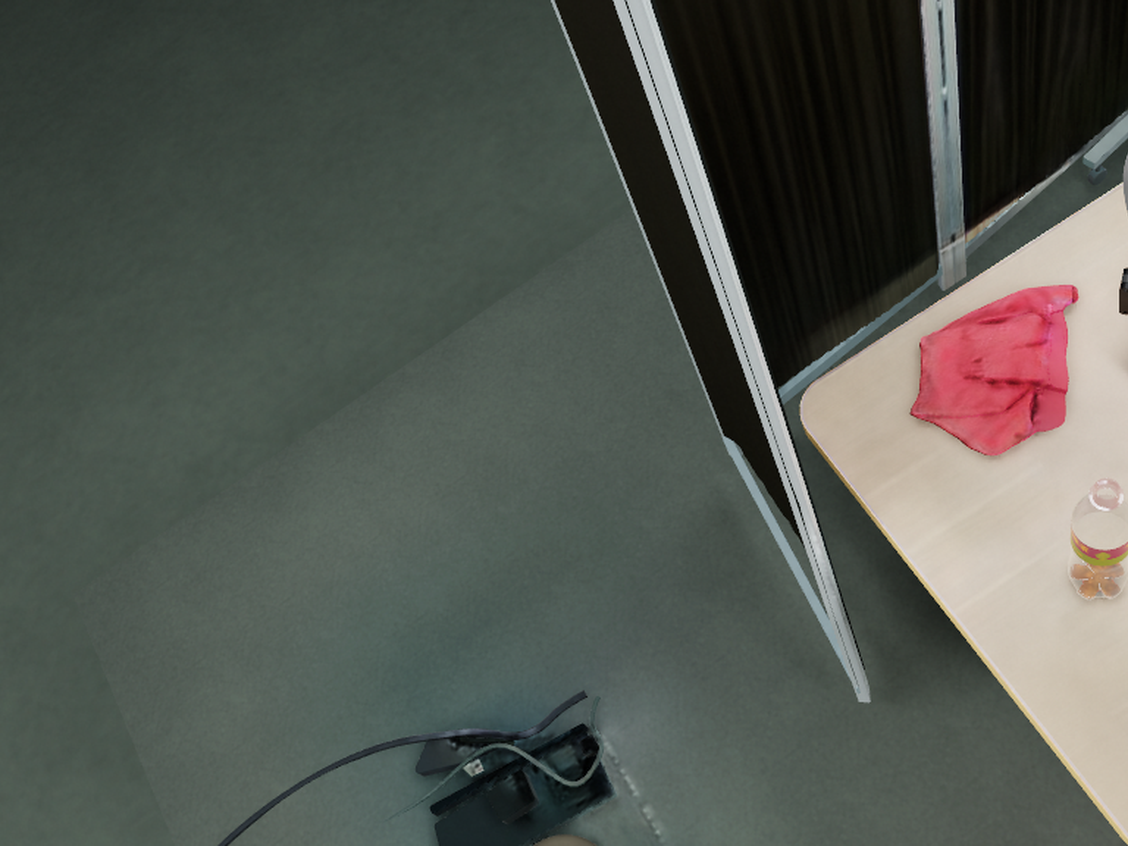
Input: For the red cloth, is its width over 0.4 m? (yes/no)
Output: No.
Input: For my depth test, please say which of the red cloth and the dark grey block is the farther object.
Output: dark grey block
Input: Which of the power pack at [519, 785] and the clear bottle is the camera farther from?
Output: power pack
